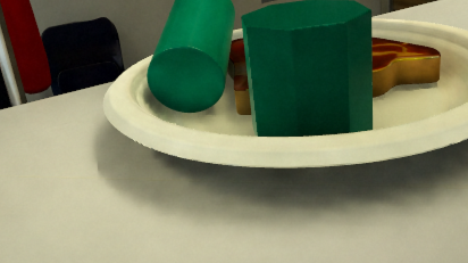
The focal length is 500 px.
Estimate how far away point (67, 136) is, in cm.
19.7
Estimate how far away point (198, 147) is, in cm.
13.4
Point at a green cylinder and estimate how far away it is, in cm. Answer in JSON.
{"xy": [197, 30], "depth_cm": 18.9}
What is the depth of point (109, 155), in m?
0.177
